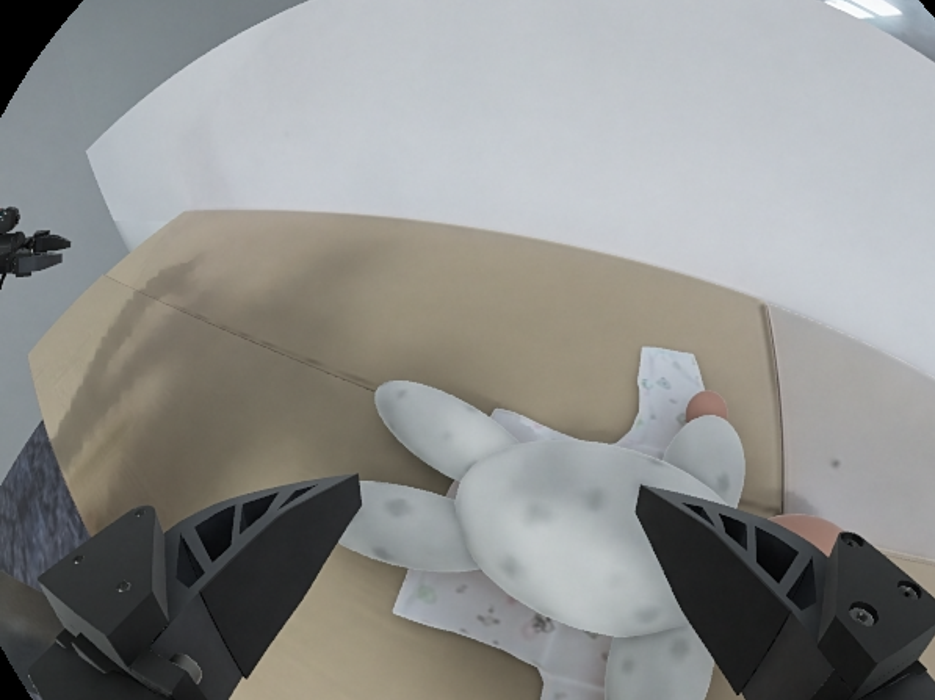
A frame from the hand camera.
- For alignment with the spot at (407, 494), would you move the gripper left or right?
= left
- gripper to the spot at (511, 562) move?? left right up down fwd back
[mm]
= right 7, down 103, forward 103
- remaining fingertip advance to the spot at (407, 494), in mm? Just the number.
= 161
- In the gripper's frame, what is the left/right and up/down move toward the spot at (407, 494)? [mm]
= left 73, down 84
